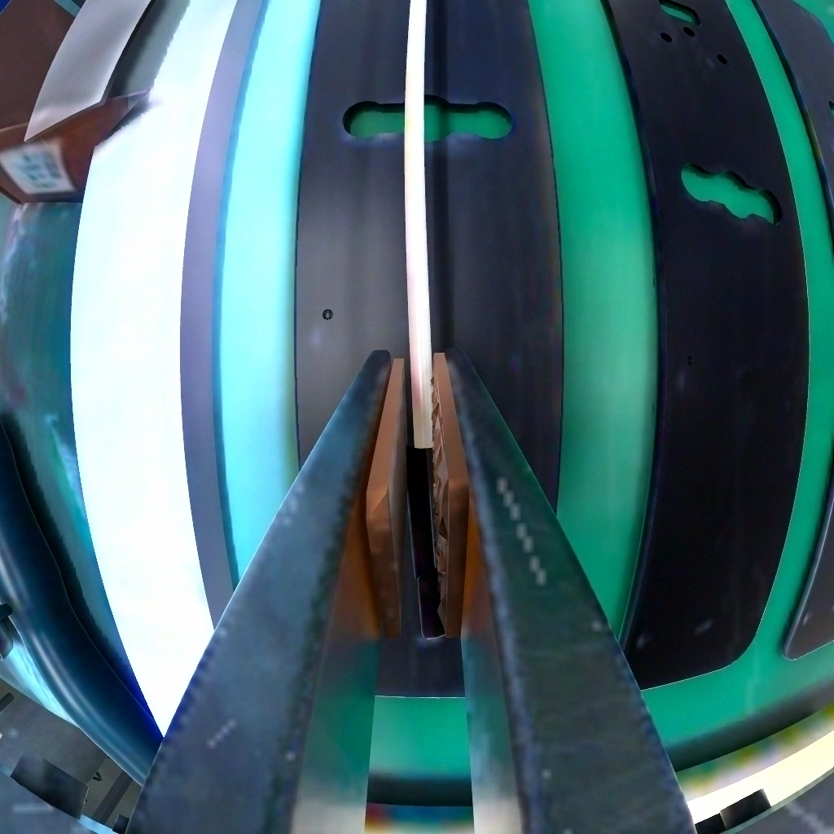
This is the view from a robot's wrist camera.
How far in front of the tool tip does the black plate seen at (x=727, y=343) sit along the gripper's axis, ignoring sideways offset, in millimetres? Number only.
25
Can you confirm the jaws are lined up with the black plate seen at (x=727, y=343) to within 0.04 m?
no
